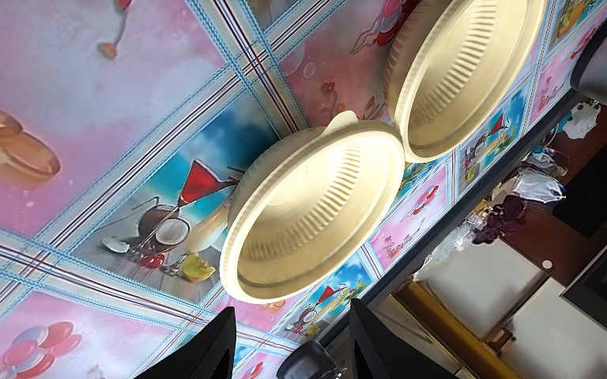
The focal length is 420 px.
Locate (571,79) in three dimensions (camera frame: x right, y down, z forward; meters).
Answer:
(0.386, -0.159, 0.604)

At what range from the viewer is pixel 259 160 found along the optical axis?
25.4 cm

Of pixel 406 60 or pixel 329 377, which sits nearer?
pixel 406 60

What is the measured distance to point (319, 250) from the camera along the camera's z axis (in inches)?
13.27

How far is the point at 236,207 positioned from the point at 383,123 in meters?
0.102

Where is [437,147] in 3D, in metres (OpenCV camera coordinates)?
(0.108, -0.034, 0.338)

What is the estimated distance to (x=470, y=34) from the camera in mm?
336

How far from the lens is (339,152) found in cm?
31.5

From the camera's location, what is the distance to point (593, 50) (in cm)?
56.0

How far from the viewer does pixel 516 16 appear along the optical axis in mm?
310

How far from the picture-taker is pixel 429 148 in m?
0.335

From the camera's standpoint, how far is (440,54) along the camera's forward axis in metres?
0.339

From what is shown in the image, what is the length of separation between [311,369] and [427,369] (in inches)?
18.87

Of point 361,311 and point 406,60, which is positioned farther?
point 406,60

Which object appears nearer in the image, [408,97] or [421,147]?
[408,97]

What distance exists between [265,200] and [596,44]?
0.567 metres

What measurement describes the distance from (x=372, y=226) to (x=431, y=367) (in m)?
0.236
